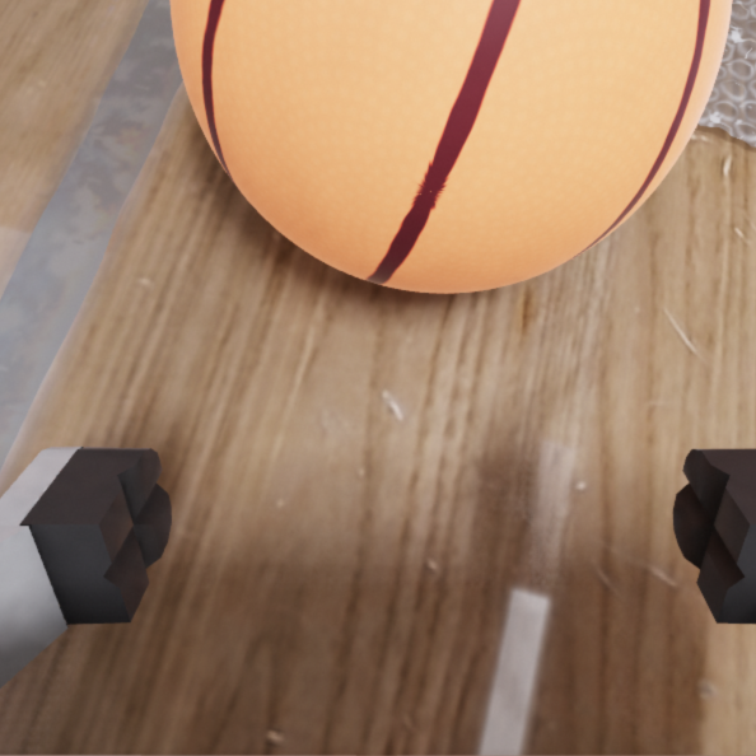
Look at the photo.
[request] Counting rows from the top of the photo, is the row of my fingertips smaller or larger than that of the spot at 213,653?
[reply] Smaller.
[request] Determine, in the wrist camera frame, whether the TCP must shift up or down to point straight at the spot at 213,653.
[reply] down
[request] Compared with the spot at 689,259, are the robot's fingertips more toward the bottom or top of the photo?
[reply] Bottom.
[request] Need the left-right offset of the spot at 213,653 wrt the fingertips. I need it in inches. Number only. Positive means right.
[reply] -1.9
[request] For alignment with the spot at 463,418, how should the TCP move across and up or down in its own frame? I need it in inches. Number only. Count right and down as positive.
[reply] 0.5, 1.5
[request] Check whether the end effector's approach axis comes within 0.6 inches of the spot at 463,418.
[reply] No.
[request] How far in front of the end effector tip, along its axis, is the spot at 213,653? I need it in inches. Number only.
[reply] 0.9
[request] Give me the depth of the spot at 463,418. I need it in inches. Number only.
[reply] 6.7
